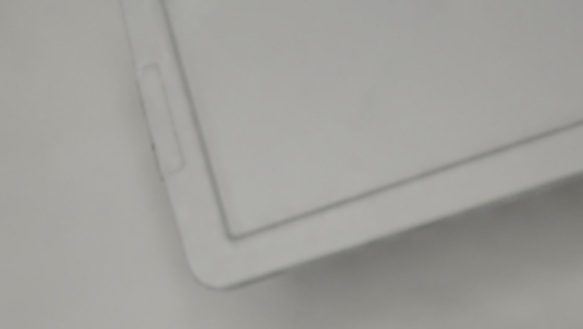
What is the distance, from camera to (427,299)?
513 millimetres

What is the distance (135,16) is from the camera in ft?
1.510

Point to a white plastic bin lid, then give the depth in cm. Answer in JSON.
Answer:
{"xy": [307, 110], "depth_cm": 43.2}

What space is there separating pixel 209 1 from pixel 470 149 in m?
0.170

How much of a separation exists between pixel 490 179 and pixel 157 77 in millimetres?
188

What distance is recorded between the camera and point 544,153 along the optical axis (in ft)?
1.328

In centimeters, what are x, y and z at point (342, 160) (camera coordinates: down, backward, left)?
(-0.3, -42.1, -2.6)

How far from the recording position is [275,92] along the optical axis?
438 millimetres

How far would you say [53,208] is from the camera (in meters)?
0.565

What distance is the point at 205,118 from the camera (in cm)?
43.9

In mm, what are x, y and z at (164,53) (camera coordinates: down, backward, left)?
(-64, -450, 74)

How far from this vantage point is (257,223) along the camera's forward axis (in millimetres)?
418

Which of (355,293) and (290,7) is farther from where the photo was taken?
(355,293)

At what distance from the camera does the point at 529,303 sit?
50.5 centimetres

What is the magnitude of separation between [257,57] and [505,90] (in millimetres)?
133

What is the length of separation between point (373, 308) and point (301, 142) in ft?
0.464
